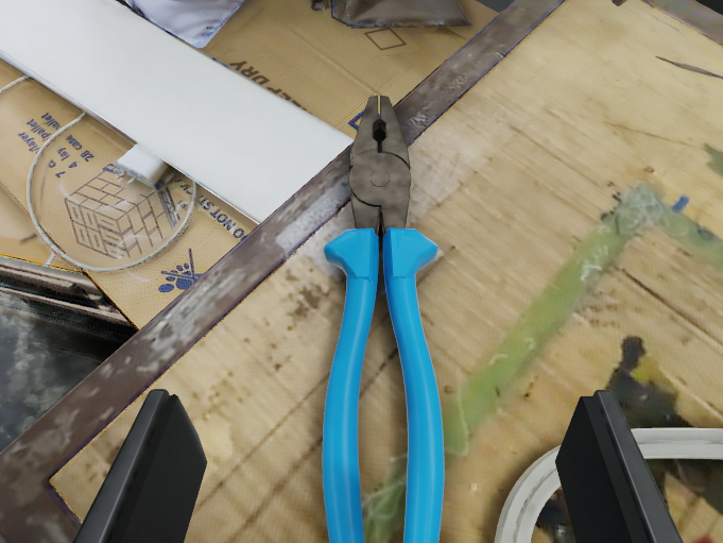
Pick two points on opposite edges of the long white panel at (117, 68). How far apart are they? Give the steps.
Actual size ~ 13.2 cm
Opposite edges: (90, 116), (147, 19)
Size in pixels = sqrt((147 - 90)**2 + (116 - 19)**2) = 113 px
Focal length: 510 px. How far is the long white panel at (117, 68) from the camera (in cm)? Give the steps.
Depth = focal length * actual size / size in pixels = 510 * 13.2 / 113 = 59.6 cm
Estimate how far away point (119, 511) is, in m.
0.09
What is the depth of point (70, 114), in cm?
56.9
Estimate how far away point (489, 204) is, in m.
0.25
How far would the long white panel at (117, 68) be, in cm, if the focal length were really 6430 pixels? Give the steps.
Depth = focal length * actual size / size in pixels = 6430 * 13.2 / 113 = 751.1 cm
